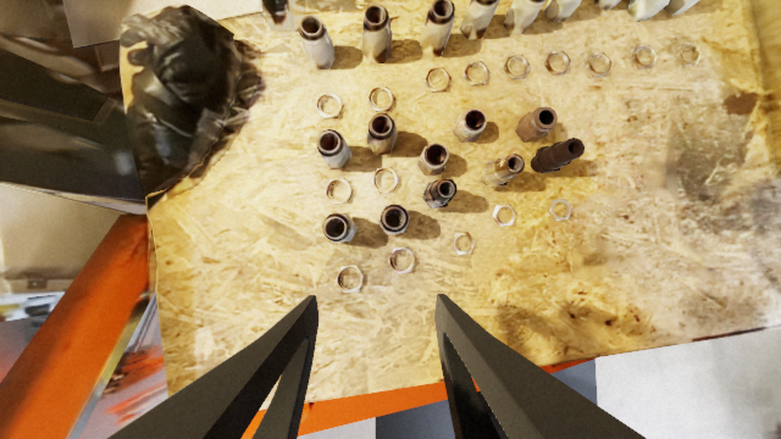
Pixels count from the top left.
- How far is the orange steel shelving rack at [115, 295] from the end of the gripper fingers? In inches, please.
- 9.9 inches.
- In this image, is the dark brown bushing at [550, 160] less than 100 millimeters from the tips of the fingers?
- No.
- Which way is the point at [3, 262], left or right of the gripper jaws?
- Left.
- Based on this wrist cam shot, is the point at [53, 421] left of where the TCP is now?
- Yes.
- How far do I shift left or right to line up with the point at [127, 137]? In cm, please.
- Left by 32.7 centimeters.
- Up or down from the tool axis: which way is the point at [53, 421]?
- Down.
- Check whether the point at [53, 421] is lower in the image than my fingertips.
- Yes.
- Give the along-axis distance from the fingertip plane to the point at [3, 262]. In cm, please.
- 13.9 centimeters.
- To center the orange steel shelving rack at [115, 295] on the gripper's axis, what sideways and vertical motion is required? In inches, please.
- Left by 8.7 inches and down by 2.9 inches.
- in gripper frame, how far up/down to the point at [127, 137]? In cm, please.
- Up by 2.7 centimeters.
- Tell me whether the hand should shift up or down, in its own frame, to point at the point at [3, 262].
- Down.
